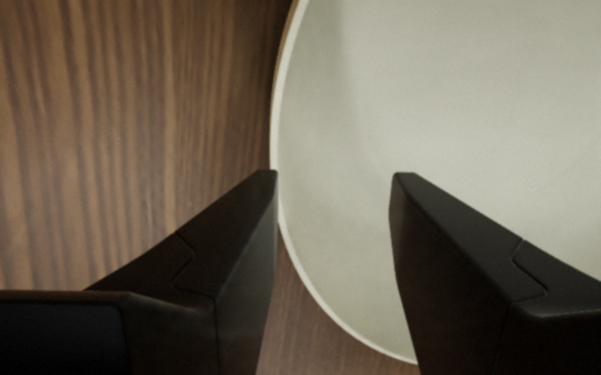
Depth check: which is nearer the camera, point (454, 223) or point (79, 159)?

Point (454, 223).

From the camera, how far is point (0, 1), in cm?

15.5 cm.

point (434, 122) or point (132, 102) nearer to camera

Point (132, 102).

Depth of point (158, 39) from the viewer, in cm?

17.1 cm.

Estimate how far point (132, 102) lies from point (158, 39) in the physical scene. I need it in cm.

2.2 cm.

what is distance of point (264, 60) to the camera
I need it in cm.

18.4 cm.

